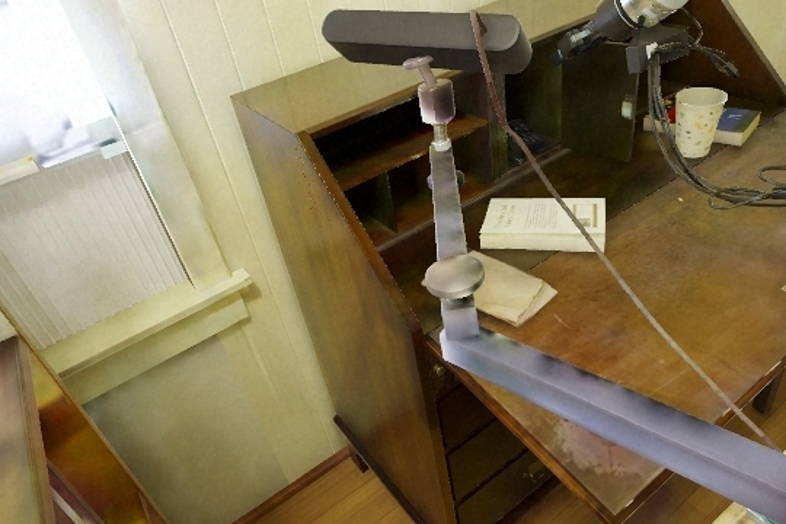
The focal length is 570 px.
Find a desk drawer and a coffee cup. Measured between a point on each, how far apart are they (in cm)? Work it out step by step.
Desk drawer: at (472, 451), depth ≈ 103.3 cm
Coffee cup: at (690, 125), depth ≈ 105.9 cm
Offset in the image plane ≈ 72.3 cm
Depth offset = 105.9 - 103.3 = 2.6 cm
Distance = √(offset in the image plane² + depth offset²) = √(72.3² + 2.6²) = 72.3 cm
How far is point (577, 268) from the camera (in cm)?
89.9
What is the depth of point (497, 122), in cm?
107.1
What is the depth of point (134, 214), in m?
1.09
